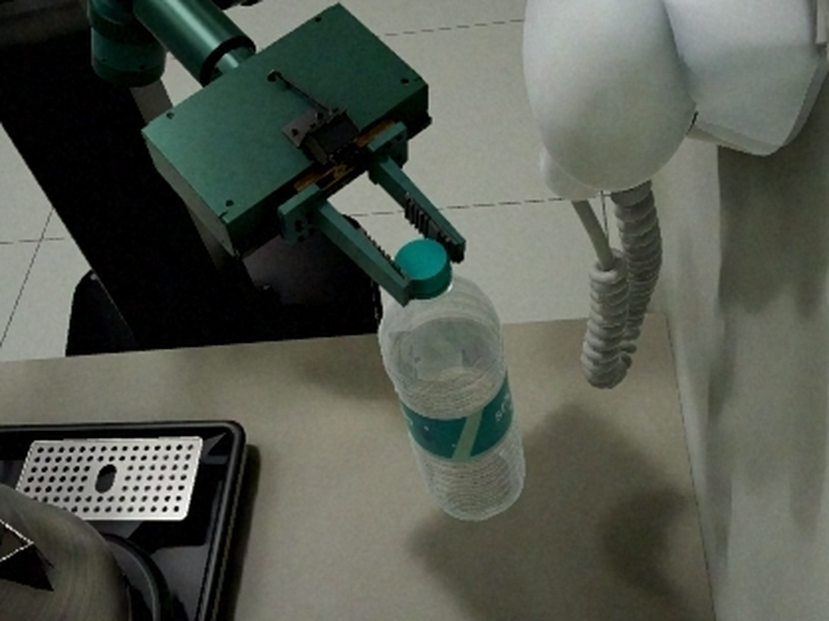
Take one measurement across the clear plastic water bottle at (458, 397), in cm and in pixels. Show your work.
True size ≈ 7.1 cm
Edges: (404, 416), (509, 381)
Apparent size = √((509 − 404)² + (416 − 381)²) = 111 px
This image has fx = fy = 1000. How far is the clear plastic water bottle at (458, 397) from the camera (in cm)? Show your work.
Depth = focal length × true size / apparent size = 1000 × 7.1 / 111 = 64.0 cm
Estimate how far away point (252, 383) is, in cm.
88.2
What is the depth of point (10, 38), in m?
0.953
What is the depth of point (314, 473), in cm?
81.1
